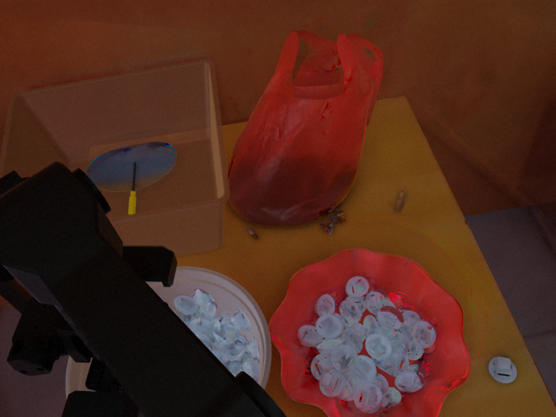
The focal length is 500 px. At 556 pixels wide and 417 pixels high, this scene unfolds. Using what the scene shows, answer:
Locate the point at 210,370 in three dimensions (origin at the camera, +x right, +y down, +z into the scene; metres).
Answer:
(-0.030, 0.072, 0.223)

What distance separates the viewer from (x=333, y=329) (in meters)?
0.65

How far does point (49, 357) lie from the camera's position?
1.336ft

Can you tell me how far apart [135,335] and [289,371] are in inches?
15.31

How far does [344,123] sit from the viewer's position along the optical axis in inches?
26.86

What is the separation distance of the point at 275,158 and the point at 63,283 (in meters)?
0.48

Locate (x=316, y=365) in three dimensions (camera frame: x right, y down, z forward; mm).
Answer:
(49, 200, 642)

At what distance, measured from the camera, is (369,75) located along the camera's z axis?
0.70 metres

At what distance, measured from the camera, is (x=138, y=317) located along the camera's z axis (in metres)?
0.24

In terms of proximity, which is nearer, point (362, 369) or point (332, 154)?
point (362, 369)

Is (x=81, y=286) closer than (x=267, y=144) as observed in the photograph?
Yes

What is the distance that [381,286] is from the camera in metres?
0.68

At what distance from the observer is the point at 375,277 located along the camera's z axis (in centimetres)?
67.8

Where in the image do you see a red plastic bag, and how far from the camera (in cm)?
[291,161], 71.8 cm

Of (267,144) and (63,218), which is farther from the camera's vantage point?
(267,144)

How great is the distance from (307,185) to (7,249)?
50.9cm

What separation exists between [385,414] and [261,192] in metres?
0.35

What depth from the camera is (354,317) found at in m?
0.67
